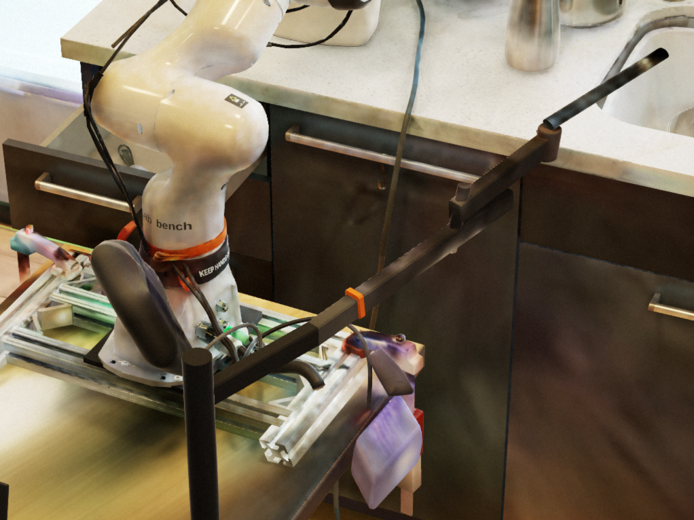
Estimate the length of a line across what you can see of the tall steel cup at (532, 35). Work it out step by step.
Physical span ≈ 8.5 cm
Endpoints: (504, 35), (560, 35)
Span in the image = 560 - 504 = 56 px
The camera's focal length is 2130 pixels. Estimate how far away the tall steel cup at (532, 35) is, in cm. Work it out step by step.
Distance = focal length · physical span / span in the image = 2130 · 8.5 / 56 = 323.3 cm
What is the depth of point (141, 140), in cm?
279.8
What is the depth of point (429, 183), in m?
3.269
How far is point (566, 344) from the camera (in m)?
3.329
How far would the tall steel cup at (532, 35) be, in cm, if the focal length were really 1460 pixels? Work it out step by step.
Distance = focal length · physical span / span in the image = 1460 · 8.5 / 56 = 221.6 cm
